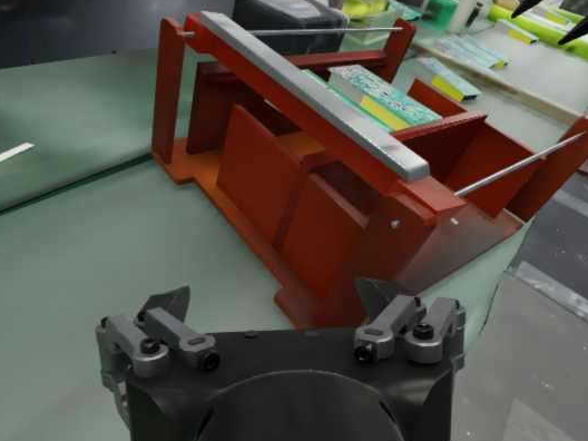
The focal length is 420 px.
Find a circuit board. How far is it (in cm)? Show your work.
Location: (441, 79)
Edge pixels: (418, 61), (475, 98)
Apparent span = √((475 − 418)² + (98 − 61)²) = 68 px
Physical span ≈ 16.0 cm
Distance = focal length × physical span ÷ apparent span = 420 × 16.0 ÷ 68 = 98.8 cm
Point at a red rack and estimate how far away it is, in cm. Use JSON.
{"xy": [276, 170], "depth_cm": 41.6}
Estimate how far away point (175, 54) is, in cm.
43.0
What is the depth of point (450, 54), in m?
1.125
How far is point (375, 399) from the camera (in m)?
0.094
